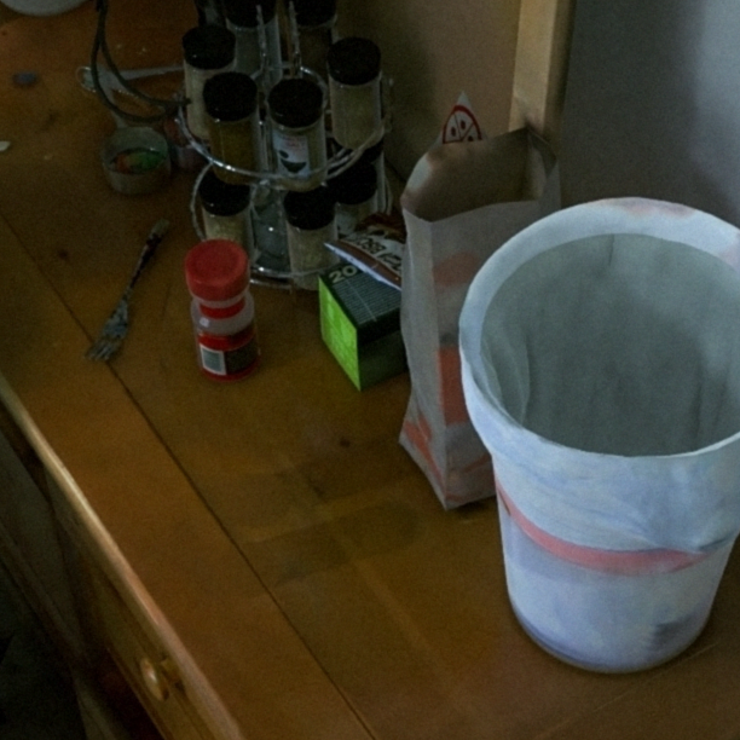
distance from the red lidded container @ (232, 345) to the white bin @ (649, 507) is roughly 0.51 meters
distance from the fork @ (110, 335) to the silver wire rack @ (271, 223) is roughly 0.18 meters
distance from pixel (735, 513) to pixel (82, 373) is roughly 0.67 meters
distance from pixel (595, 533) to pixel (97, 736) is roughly 0.98 meters
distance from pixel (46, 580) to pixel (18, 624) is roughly 0.27 meters
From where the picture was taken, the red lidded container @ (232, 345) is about 1.92 meters away.
